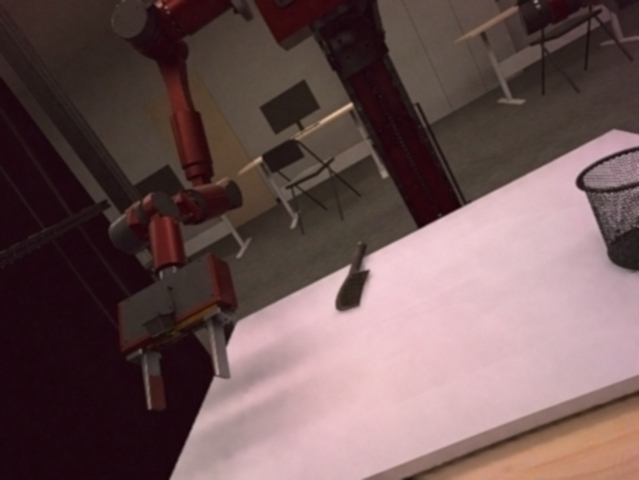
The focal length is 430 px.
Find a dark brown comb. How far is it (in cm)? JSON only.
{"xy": [350, 291], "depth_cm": 73.7}
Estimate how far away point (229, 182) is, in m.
0.964
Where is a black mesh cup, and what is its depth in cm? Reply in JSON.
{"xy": [631, 262], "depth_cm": 44.5}
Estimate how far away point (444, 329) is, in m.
0.520
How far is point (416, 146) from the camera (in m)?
1.211
